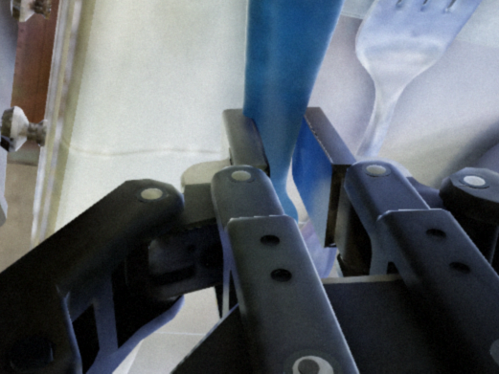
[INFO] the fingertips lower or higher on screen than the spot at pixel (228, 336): higher
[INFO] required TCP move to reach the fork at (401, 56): 0.040 meters to the right, 0.018 meters up, 0.015 meters forward
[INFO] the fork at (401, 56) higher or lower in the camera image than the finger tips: higher
